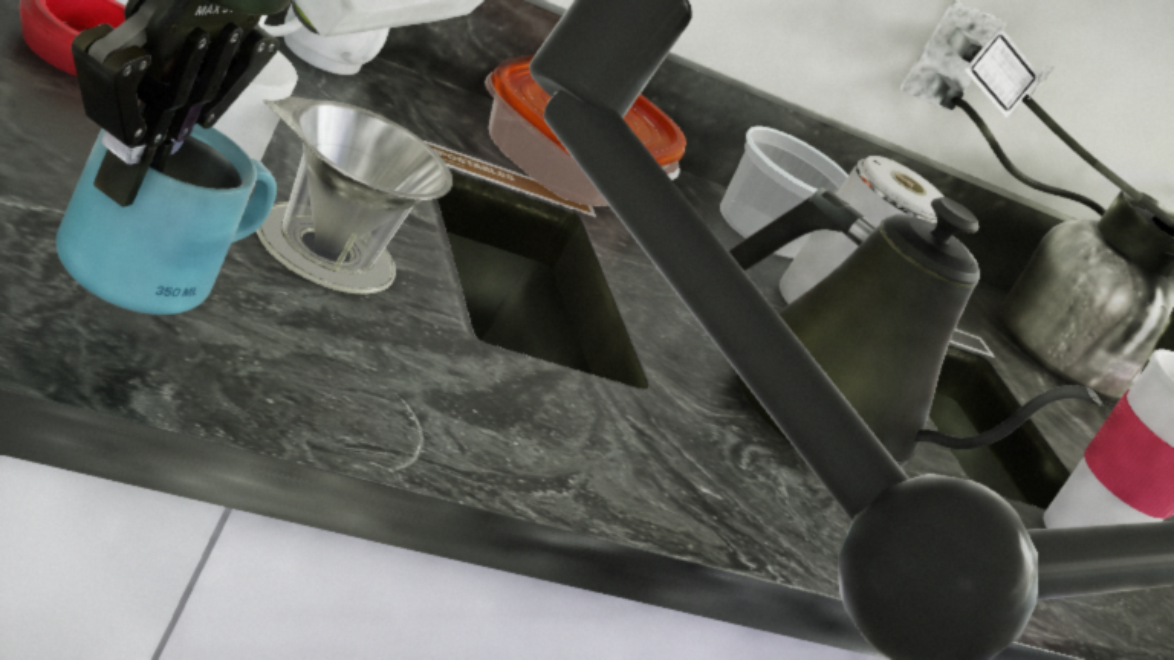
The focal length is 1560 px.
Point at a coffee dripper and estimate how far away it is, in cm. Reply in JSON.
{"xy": [323, 236], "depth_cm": 99.1}
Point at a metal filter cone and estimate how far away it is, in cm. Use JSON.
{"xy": [323, 159], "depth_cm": 95.1}
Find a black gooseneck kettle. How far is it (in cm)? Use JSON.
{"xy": [896, 335], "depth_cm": 109.8}
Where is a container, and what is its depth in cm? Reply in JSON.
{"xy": [549, 171], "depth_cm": 127.9}
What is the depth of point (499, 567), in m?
0.91
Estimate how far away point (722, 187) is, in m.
1.51
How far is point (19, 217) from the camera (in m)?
0.90
